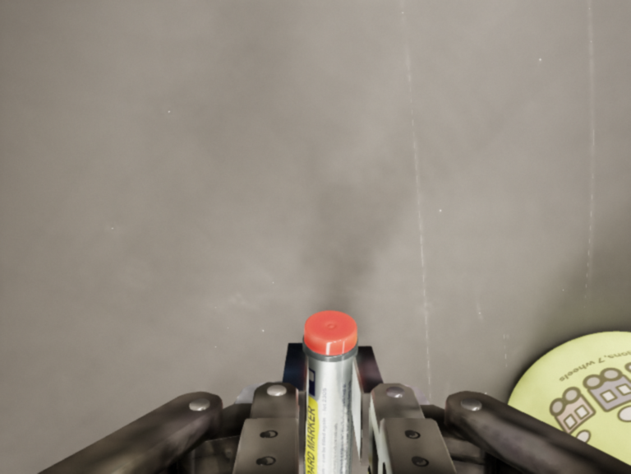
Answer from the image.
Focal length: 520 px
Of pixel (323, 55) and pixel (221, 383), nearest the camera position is pixel (323, 55).
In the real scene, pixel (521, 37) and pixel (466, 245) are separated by 0.079m, point to point.
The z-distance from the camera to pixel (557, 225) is 0.204m.
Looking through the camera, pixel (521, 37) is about 0.181m away.
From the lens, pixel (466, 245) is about 0.206m away.
